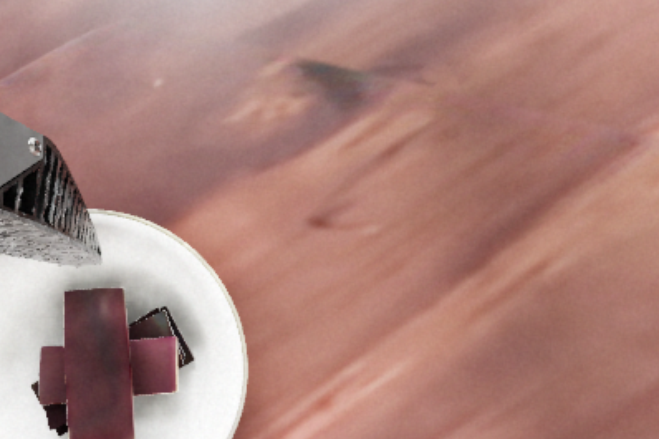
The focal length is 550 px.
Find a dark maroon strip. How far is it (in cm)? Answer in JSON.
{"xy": [88, 338], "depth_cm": 20.9}
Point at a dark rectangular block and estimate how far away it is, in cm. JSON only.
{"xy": [154, 327], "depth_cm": 21.6}
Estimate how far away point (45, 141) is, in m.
0.148
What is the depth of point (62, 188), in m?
0.155
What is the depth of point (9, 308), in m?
0.209
